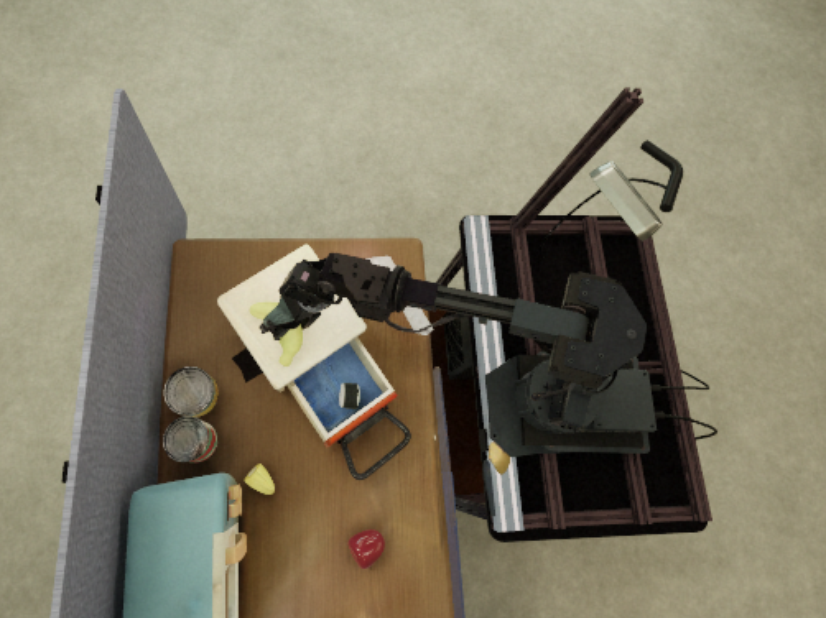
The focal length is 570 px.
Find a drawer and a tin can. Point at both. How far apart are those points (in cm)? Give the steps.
Drawer: pixel (364, 419), depth ~ 75.7 cm
Tin can: pixel (203, 390), depth ~ 78.6 cm
Gap in the image plane ~ 22.5 cm
Depth gap = 78.6 - 75.7 = 2.9 cm
Distance = sqrt(gap in the image plane**2 + depth gap**2) = sqrt(22.5**2 + 2.9**2) = 22.7 cm
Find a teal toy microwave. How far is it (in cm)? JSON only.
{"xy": [165, 553], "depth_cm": 62.9}
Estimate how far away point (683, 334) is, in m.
1.641
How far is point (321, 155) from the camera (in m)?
1.724
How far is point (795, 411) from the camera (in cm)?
159.6
